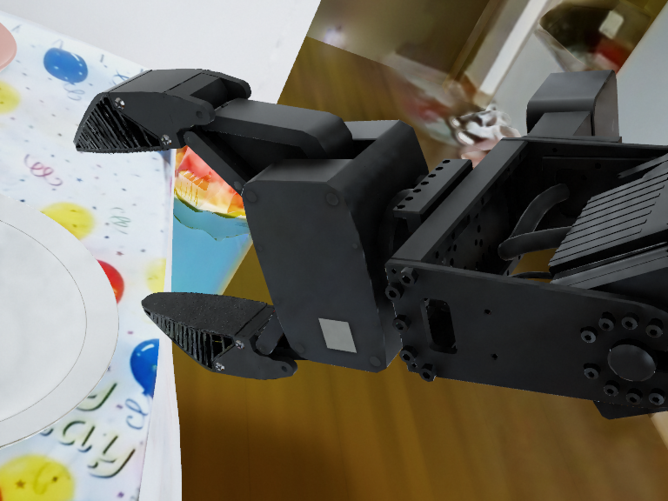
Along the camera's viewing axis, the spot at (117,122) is 311mm out.
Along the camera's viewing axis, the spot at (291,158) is 283mm out.
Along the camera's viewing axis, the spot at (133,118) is 305mm out.
